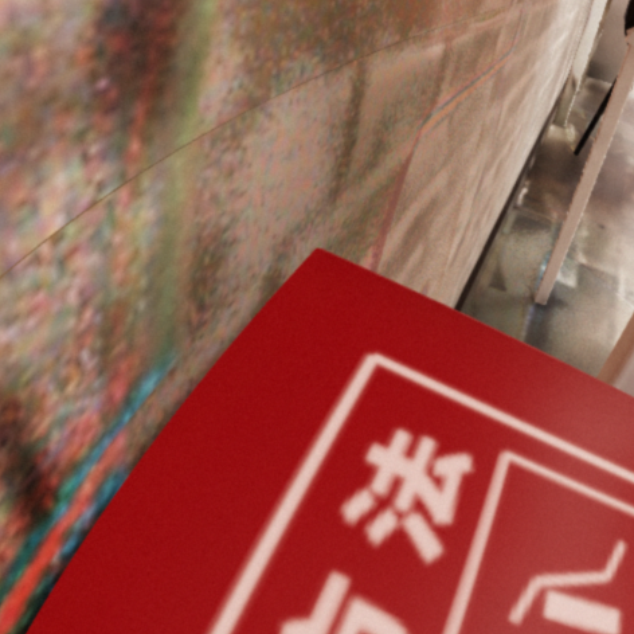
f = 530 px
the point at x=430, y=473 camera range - 10.5 cm
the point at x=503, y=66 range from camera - 45.7 cm
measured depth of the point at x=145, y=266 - 12.1 cm
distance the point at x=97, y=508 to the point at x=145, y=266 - 6.3 cm
